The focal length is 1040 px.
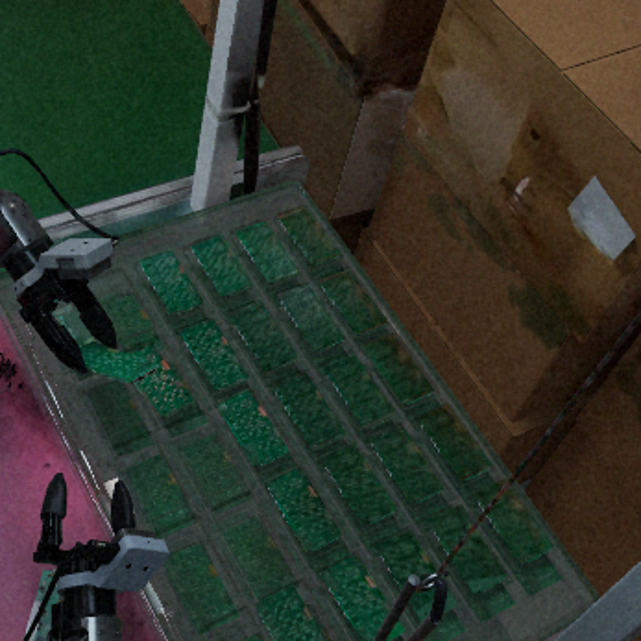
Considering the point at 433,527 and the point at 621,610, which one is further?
the point at 433,527

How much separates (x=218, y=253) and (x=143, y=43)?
506 millimetres

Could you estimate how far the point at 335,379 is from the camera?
1.253m

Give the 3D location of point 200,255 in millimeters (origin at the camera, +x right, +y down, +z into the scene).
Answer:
(-154, -83, 1324)

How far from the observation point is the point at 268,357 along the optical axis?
1253 mm

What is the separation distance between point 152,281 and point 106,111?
15.38 inches

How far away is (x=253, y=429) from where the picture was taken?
1190mm

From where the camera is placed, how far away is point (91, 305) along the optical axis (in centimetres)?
108.0

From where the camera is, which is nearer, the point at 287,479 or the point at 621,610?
the point at 621,610

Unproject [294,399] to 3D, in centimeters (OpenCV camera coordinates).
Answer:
(-3.1, 9.4, 122.5)

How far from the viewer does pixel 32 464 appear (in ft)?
3.849

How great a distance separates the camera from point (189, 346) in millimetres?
1239

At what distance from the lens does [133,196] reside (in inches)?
57.15

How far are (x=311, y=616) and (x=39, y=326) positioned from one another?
408 mm

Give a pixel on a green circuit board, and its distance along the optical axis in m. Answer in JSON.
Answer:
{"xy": [139, 370], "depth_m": 1.034}

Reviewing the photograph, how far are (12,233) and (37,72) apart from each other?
24.97 inches

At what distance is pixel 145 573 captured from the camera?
3.082ft
